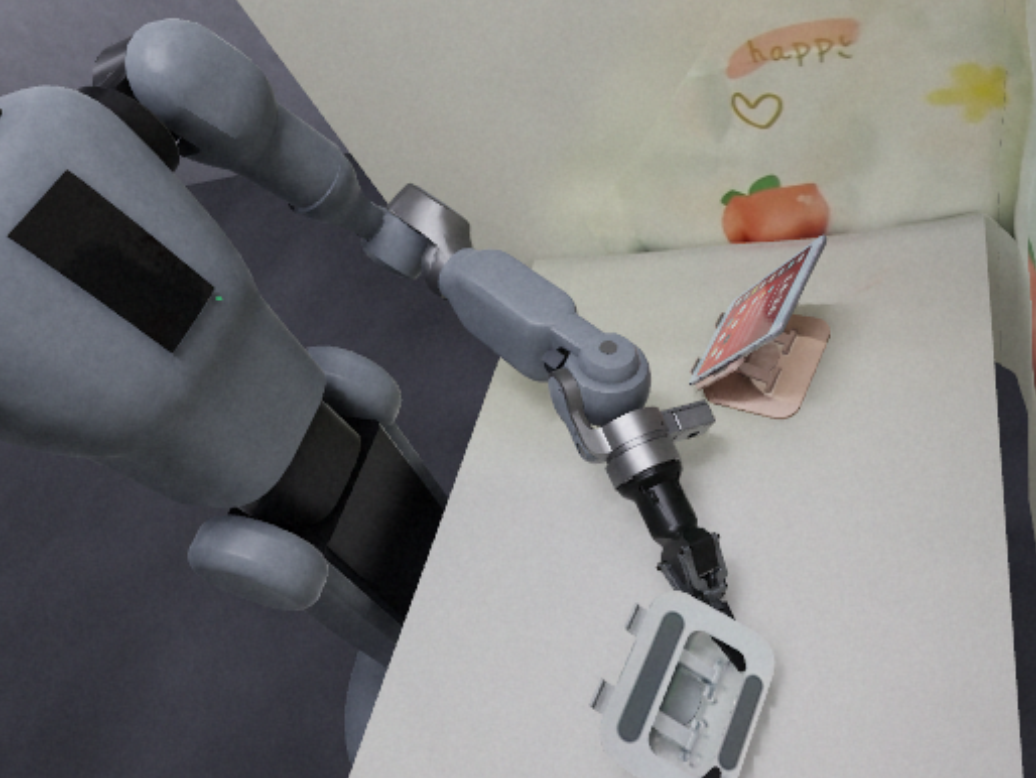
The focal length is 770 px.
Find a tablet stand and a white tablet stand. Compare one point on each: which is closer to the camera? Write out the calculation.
Tablet stand: pixel (758, 385), depth ≈ 89.0 cm
White tablet stand: pixel (684, 718), depth ≈ 69.8 cm
Compare the depths: 69.8 < 89.0
Closer: white tablet stand
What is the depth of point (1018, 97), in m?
0.781
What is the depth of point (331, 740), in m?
1.650
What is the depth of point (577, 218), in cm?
109.4
